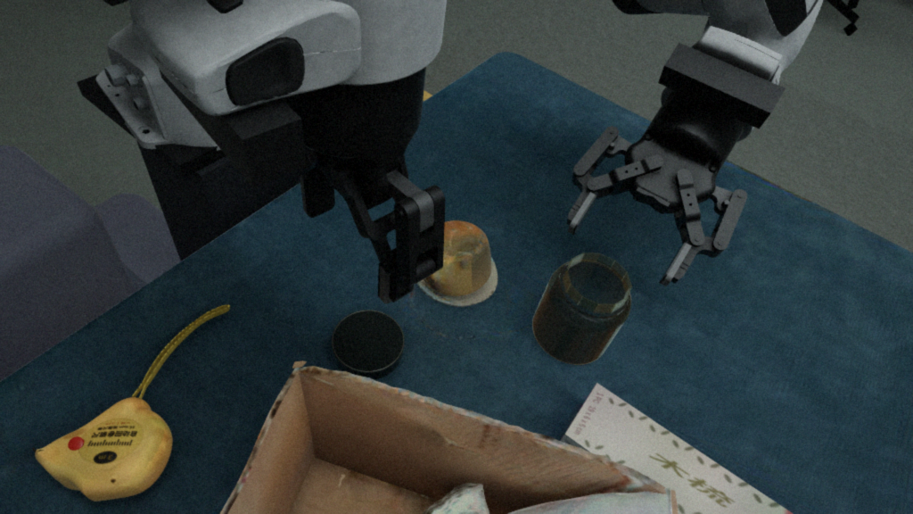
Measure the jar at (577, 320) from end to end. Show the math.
Actual size ≈ 11.0 cm
Opposite edges: (558, 359), (609, 257)
Size in the image = √((609 − 558)² + (359 − 257)²) = 114 px
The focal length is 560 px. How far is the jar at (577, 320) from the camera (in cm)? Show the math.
Distance = focal length × actual size ÷ size in the image = 560 × 11.0 ÷ 114 = 54.0 cm
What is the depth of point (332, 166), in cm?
33.0
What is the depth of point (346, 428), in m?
0.392
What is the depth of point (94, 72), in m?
1.891
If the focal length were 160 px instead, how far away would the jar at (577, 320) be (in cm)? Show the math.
Distance = focal length × actual size ÷ size in the image = 160 × 11.0 ÷ 114 = 15.4 cm
